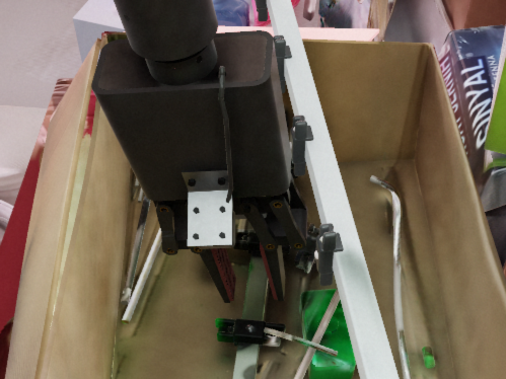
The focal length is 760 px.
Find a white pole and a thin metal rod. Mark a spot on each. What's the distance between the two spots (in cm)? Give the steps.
White pole: pixel (369, 350), depth ≈ 41.6 cm
Thin metal rod: pixel (400, 329), depth ≈ 60.9 cm
Difference across the image ≈ 3.7 cm
Depth difference = 60.9 − 41.6 = 19.3 cm
Straight-line distance = √(difference across the image² + depth difference²) = √(3.7² + 19.3²) = 19.7 cm
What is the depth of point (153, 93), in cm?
40.1
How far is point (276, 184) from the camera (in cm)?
46.2
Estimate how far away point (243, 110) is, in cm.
41.0
